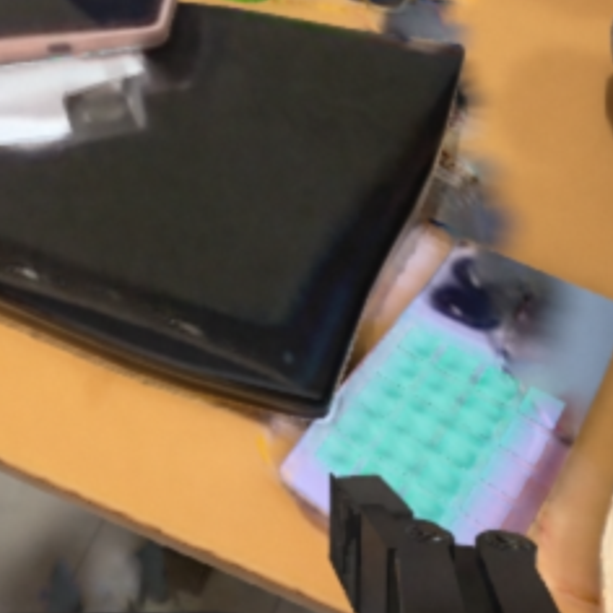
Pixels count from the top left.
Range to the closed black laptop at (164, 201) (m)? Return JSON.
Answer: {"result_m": 0.311}
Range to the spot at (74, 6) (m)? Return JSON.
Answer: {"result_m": 0.369}
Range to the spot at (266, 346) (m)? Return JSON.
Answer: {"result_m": 0.268}
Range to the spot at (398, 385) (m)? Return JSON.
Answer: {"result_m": 0.274}
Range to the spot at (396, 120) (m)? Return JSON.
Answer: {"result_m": 0.329}
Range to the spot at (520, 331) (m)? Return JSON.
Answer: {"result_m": 0.289}
